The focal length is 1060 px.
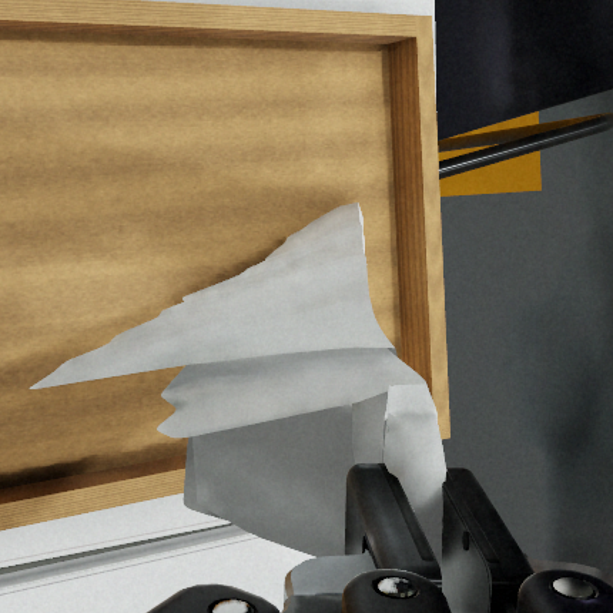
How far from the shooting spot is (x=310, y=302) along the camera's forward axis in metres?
0.236

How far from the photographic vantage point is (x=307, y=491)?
20.3 centimetres

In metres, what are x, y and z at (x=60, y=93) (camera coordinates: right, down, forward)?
(-0.079, -0.069, 0.335)

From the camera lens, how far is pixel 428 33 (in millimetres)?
399

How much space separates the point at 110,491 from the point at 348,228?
11.2 centimetres

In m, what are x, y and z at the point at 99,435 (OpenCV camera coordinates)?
(-0.069, 0.043, 0.350)

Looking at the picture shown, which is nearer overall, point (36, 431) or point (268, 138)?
point (36, 431)

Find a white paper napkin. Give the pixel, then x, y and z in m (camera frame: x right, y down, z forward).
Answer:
[281,374], at (-0.005, 0.013, 0.199)

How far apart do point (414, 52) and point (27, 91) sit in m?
0.148

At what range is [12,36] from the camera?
325 mm

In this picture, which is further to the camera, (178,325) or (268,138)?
(268,138)

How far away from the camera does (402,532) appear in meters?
0.143

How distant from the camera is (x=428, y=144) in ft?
1.319

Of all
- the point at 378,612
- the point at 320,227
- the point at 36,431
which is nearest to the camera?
the point at 378,612

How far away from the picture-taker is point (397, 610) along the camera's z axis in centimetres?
11.9

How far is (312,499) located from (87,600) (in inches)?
7.43

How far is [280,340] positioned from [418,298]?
0.208m

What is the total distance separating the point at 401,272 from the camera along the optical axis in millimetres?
417
